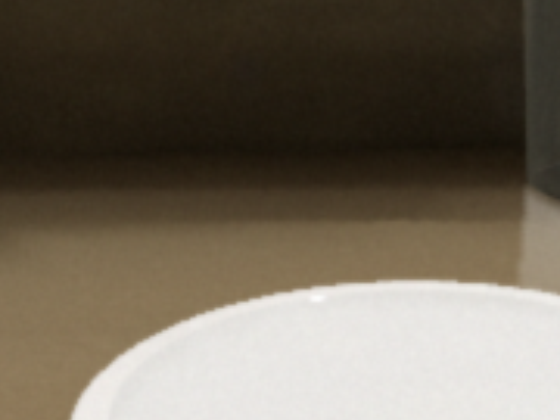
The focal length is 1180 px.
Input: In this picture, how far from the camera is the spot at pixel (458, 73) in millimetres?
Output: Approximately 663 millimetres
Input: Can you measure the spot at pixel (458, 73) to the spot at pixel (437, 94) in millimetres?
Output: Approximately 17 millimetres
Input: What's the range from the camera to the spot at pixel (437, 94) in millimetres?
Output: Approximately 667 millimetres
Input: Need depth of the spot at pixel (7, 17) from the camera. (Unit: millimetres)
Output: Approximately 669 millimetres
Input: how far apart the spot at pixel (7, 17) and the spot at pixel (343, 48)
(Unit: millimetres)
Output: Approximately 181 millimetres
Input: Tell me how far into the scene the spot at pixel (175, 35) sits, measured from the camera. (Unit: millimetres)
Output: Approximately 667 millimetres
